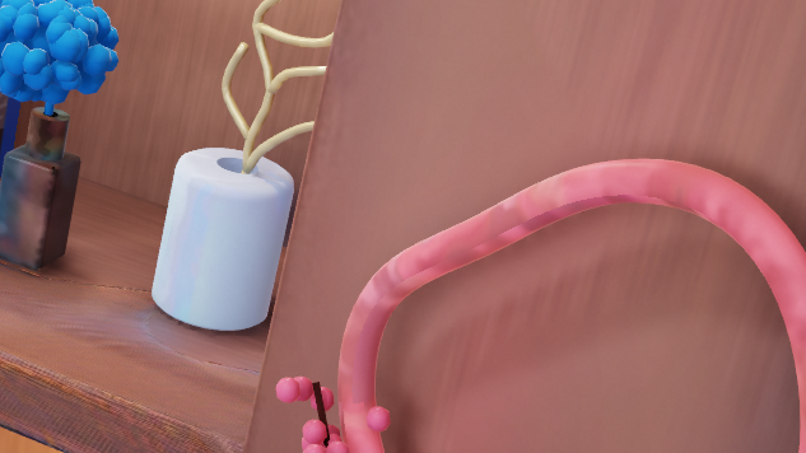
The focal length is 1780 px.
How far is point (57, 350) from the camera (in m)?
1.093
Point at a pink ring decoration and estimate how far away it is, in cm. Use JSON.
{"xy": [573, 197], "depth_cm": 76.5}
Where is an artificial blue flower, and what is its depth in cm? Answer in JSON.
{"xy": [59, 54], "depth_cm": 110.1}
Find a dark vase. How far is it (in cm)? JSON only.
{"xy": [41, 199], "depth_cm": 117.2}
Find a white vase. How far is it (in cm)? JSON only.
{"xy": [204, 278], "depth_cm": 114.8}
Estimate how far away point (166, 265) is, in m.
1.164
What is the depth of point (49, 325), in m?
1.123
